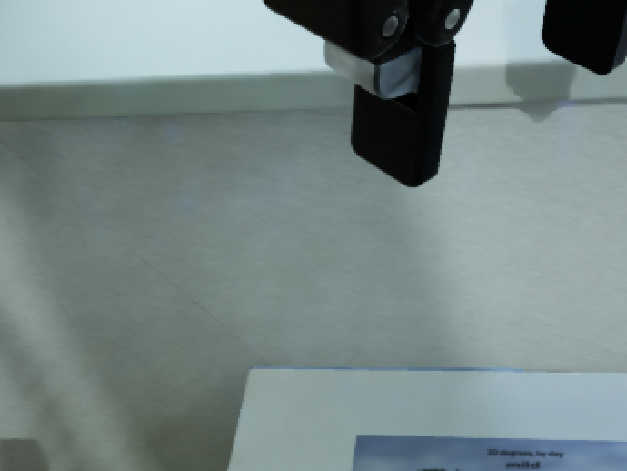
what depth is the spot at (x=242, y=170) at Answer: The distance between the camera and the spot at (x=242, y=170) comes out to 18.6 inches.
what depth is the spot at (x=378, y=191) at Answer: The distance between the camera and the spot at (x=378, y=191) comes out to 18.6 inches.
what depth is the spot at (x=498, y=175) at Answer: The distance between the camera and the spot at (x=498, y=175) comes out to 18.1 inches.
